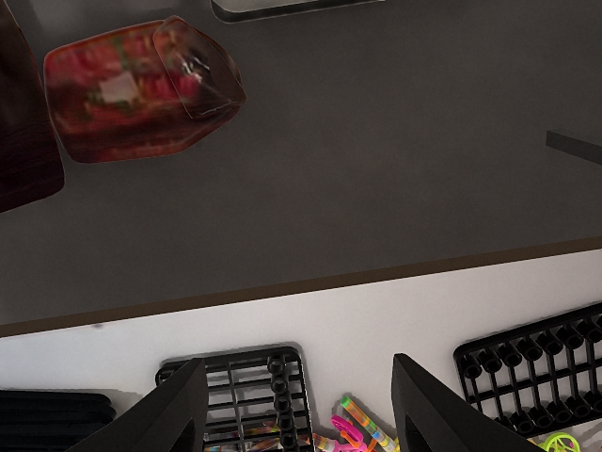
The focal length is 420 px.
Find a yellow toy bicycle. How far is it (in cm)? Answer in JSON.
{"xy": [554, 437], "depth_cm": 33.4}
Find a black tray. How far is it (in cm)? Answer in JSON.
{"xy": [28, 407], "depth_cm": 30.4}
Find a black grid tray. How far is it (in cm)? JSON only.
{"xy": [539, 411], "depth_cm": 33.4}
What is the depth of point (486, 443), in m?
0.065
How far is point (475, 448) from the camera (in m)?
0.064
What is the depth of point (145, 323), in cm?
29.6
